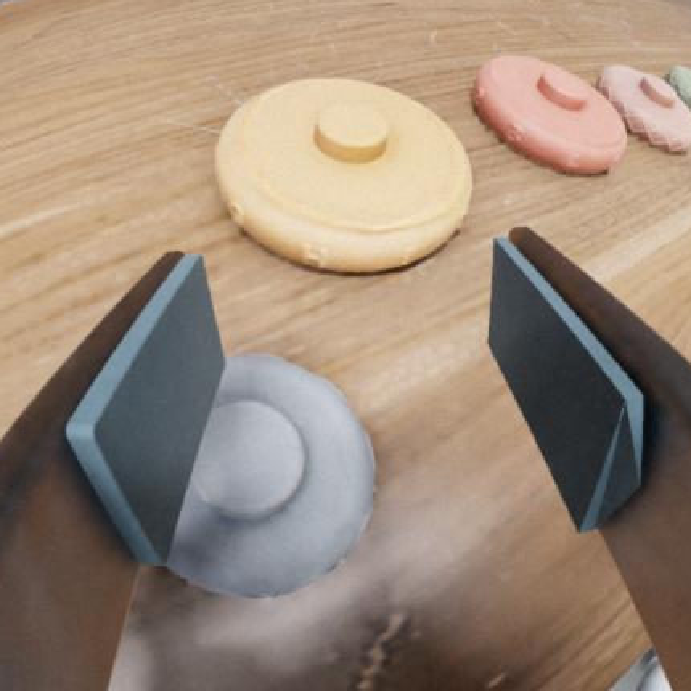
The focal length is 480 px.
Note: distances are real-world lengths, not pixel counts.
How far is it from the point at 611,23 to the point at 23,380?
0.500 m

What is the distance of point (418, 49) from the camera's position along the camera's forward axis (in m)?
0.228

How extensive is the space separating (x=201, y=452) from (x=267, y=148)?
101mm

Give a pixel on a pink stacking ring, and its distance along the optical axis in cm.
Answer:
(654, 106), 21.5 cm

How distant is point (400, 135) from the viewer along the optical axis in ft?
0.525

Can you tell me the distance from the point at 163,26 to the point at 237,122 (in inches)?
5.01

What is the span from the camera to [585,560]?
0.383 feet

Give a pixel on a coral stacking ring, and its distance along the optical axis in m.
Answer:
(593, 140), 0.183 m

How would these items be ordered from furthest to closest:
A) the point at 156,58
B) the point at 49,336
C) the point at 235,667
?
the point at 156,58, the point at 49,336, the point at 235,667

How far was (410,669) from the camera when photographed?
0.329ft

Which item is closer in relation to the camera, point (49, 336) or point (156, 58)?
point (49, 336)

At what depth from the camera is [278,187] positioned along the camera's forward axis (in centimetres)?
14.1

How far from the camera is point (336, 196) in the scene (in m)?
0.142

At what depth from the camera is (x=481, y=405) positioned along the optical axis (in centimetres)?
13.6

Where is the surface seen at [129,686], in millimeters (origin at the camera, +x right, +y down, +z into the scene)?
(-52, 83, 88)

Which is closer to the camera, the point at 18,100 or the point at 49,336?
the point at 49,336

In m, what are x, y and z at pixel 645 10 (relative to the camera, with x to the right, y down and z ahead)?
(0.353, -0.383, 0.391)

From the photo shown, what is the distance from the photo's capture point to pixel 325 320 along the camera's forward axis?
14.2 cm

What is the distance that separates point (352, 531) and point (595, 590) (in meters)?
0.075

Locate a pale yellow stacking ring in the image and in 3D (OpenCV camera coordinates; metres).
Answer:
(396, 161), at (0.017, -0.061, 0.153)
